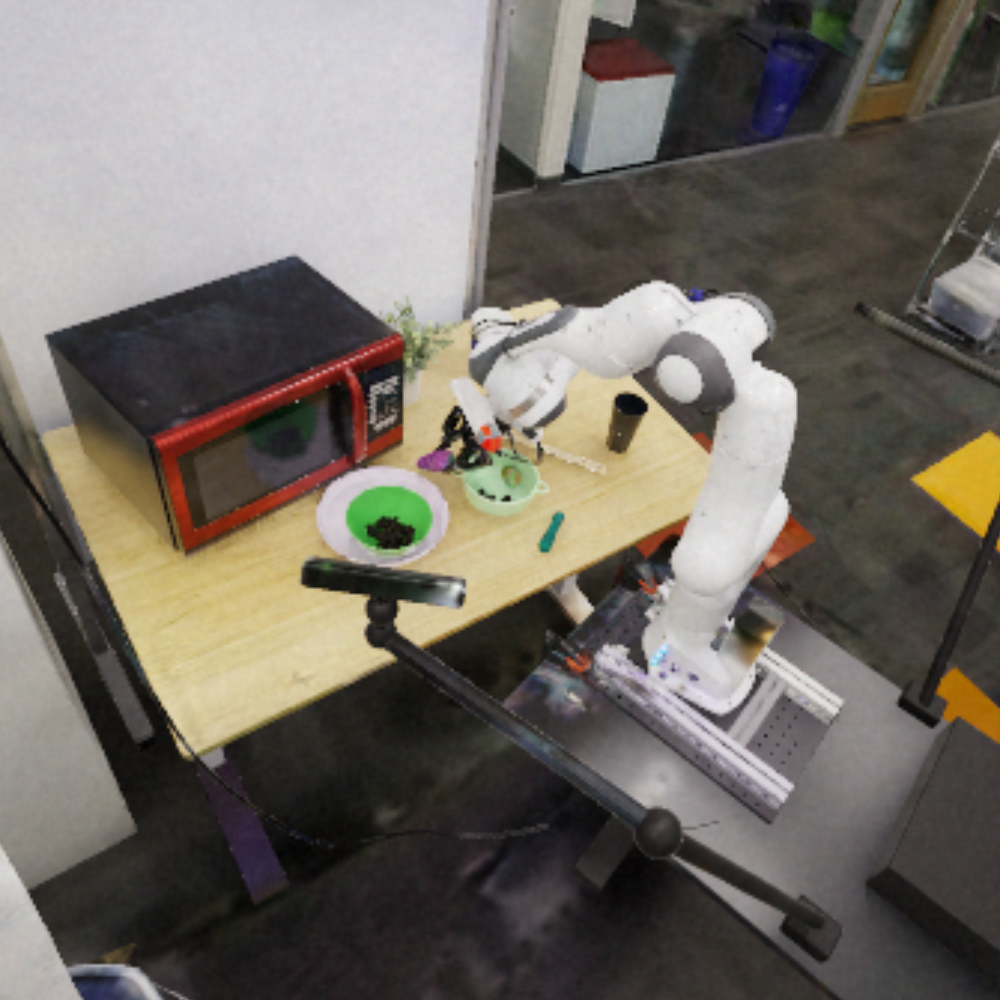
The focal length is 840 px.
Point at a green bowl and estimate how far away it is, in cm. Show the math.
Pixel: (410, 511)
Opposite edges: (346, 522), (432, 522)
Apparent size = 432 - 346 = 86 px
Actual size: about 15.8 cm
Depth = focal length * actual size / apparent size = 840 * 15.8 / 86 = 154.3 cm
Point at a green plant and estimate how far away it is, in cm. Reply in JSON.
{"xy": [413, 383], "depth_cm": 174.6}
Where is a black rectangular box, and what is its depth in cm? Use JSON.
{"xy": [956, 831], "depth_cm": 139.8}
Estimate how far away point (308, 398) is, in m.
1.45
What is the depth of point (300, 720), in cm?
216.7
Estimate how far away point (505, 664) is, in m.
2.40
